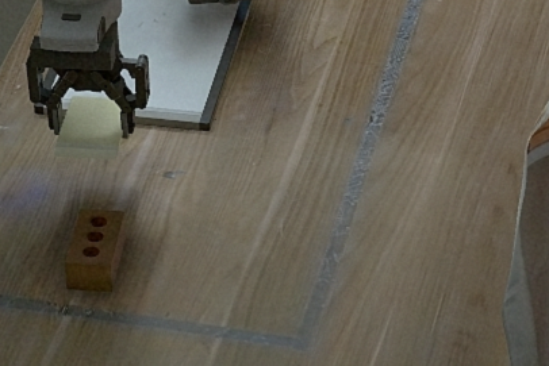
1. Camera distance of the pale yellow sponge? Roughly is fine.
~3.8 m
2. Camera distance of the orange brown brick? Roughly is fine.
~3.8 m
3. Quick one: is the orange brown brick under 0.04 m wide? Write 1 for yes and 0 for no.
0
